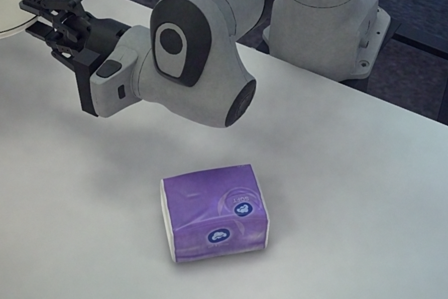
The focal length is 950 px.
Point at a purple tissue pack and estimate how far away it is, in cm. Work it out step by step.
Pixel: (210, 196)
Edges: (164, 221), (265, 204)
Size in pixels = sqrt((265 - 164)**2 + (221 - 204)**2) = 102 px
Real size ~ 12.8 cm
Distance from the camera = focal length * real size / size in pixels = 950 * 12.8 / 102 = 119.2 cm
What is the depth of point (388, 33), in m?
1.53
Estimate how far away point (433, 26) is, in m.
2.66
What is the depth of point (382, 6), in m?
2.72
